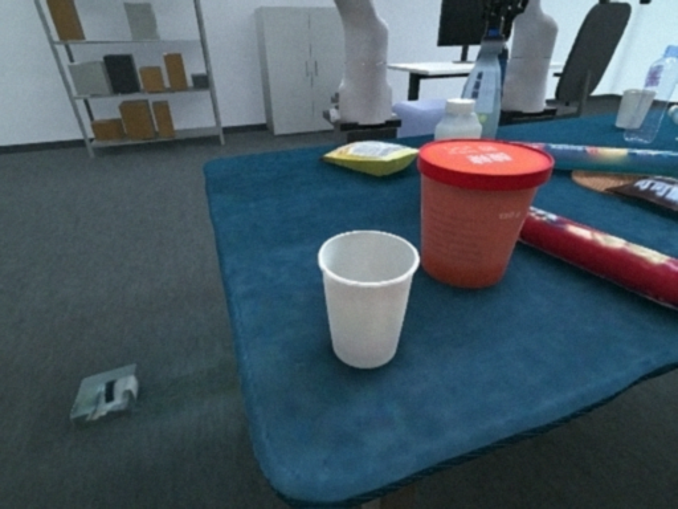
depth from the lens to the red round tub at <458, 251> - 34.1 cm.
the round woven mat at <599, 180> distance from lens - 60.1 cm.
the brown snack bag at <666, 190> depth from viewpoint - 50.3 cm.
